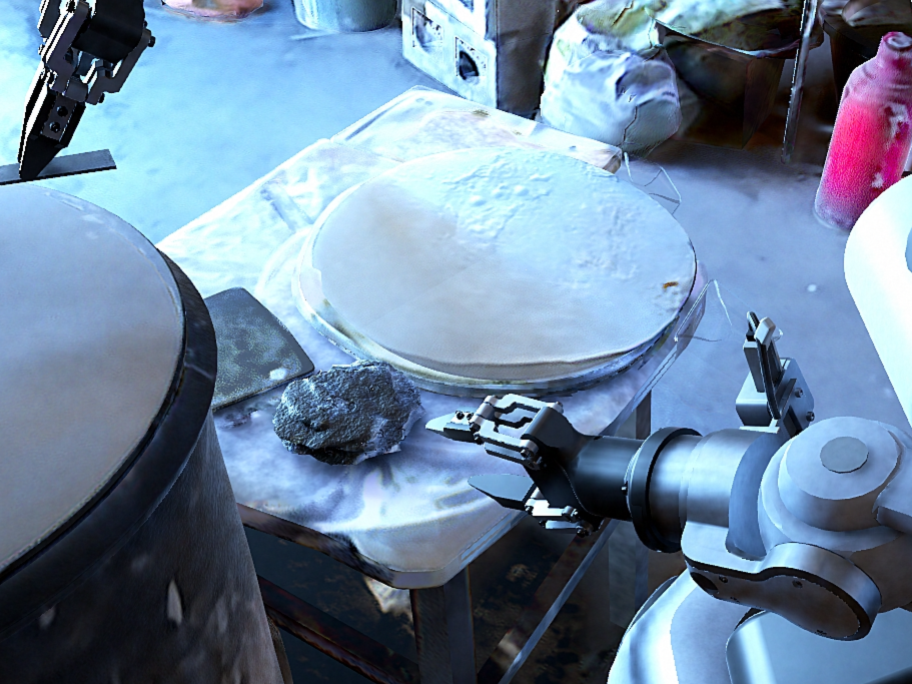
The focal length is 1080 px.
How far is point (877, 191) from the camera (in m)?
2.088
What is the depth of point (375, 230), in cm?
109.5
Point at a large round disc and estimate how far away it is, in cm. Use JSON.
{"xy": [619, 265], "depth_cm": 105.8}
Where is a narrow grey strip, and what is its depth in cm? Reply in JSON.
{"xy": [105, 162], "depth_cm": 60.7}
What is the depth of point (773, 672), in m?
1.011
